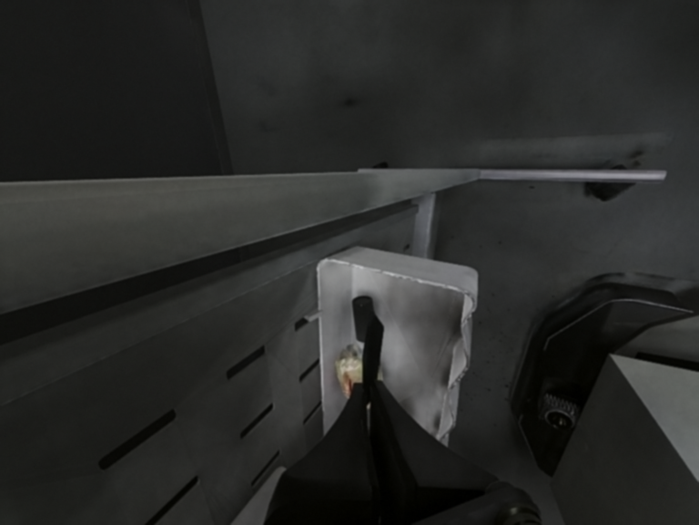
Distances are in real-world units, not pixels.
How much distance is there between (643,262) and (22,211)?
2.610 feet

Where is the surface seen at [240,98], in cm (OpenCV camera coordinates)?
(-41.3, -62.1, 95.2)

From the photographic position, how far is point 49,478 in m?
0.07

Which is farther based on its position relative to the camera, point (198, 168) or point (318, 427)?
point (198, 168)

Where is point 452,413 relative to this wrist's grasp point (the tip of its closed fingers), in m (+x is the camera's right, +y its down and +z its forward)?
(0.046, 0.011, 0.009)

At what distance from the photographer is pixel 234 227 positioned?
75 millimetres

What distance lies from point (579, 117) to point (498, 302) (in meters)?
0.44

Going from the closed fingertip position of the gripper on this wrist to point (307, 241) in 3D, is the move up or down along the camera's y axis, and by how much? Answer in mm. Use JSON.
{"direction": "up", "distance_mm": 81}

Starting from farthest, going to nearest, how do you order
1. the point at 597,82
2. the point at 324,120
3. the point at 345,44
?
the point at 324,120 > the point at 345,44 > the point at 597,82

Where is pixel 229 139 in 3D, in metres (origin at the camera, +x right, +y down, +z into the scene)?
(-0.505, -0.517, 1.058)

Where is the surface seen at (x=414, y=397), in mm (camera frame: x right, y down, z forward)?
(49, 103, 190)

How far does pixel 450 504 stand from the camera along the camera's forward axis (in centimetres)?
5.2

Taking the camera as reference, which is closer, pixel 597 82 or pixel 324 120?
pixel 597 82

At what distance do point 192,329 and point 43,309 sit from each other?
1.02 meters

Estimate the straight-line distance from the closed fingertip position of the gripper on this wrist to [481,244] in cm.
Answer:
64.2

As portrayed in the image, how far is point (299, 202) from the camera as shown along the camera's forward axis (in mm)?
95

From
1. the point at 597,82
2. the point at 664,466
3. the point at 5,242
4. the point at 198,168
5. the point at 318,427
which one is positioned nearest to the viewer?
the point at 5,242

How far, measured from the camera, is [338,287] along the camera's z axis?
0.17m

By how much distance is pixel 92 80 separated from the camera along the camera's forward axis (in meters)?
0.72

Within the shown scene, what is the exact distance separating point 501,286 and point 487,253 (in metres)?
0.10

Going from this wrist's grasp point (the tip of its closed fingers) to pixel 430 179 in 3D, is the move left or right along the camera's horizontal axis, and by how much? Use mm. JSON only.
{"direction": "right", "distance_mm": 66}

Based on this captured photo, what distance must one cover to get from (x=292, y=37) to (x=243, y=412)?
3.267 feet

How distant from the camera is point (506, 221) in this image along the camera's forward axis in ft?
2.00

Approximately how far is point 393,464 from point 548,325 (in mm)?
689

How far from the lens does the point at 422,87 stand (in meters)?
0.62

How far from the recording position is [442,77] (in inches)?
23.19

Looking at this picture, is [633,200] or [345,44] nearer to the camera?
[633,200]
